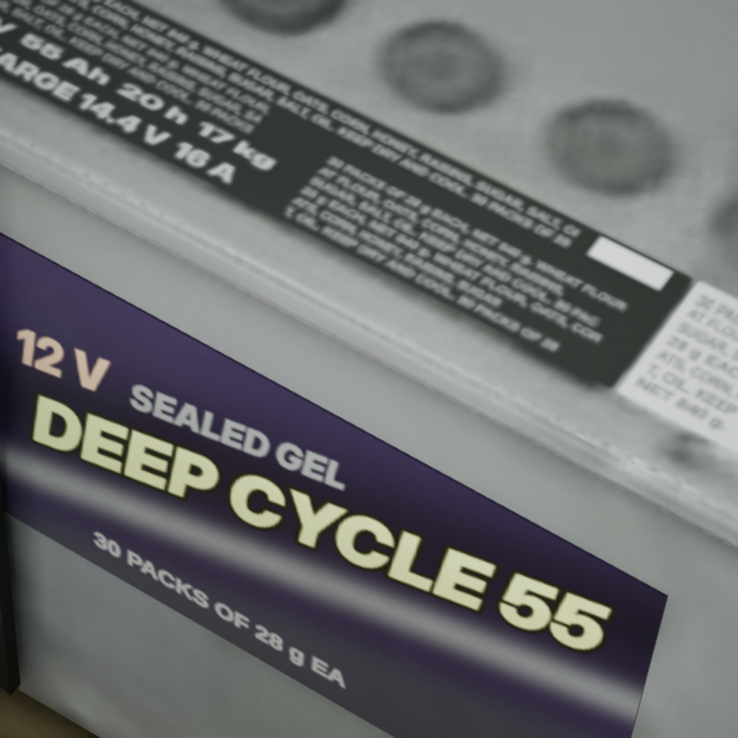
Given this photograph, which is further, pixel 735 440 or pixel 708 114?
pixel 708 114

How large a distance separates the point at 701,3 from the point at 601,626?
0.413 ft

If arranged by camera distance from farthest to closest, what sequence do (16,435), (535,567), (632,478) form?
(16,435) > (535,567) > (632,478)

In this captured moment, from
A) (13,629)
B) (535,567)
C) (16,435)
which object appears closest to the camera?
(535,567)

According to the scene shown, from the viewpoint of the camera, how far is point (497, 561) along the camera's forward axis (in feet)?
1.790

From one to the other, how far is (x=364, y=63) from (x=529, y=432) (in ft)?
0.291

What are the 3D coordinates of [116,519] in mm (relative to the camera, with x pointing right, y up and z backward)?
(-54, -32, -616)

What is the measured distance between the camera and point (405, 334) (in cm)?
51.3

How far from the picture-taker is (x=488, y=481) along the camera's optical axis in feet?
1.740

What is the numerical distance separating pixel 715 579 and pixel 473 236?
76mm

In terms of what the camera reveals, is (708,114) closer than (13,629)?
Yes

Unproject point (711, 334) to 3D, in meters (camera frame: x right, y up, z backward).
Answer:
(0.061, 0.006, -0.517)

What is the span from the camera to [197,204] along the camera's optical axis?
53.0 centimetres

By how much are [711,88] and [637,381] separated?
0.075 meters

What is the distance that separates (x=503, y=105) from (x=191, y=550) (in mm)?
122

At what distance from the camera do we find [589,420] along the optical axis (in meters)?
0.503

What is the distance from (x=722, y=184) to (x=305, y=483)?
3.94 inches

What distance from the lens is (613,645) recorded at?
543 millimetres

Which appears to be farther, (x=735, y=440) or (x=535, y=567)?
(x=535, y=567)

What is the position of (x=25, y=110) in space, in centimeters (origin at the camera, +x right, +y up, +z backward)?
(-6.4, 4.8, -54.2)

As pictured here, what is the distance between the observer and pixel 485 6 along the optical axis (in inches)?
22.31

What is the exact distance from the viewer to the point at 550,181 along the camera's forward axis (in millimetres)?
538

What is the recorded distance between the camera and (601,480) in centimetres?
51.1
